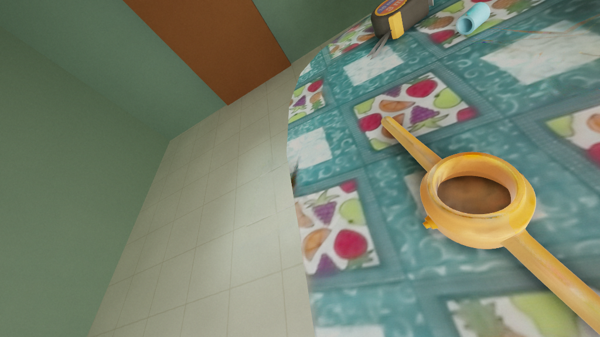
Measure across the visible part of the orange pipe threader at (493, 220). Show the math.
Real size ≈ 5.0 cm
Edge pixels: (477, 248), (522, 174)
Apparent size = √((522 − 477)² + (248 − 174)²) = 87 px
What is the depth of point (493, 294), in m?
0.127
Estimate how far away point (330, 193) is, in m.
0.222
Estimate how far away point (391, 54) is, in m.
0.293
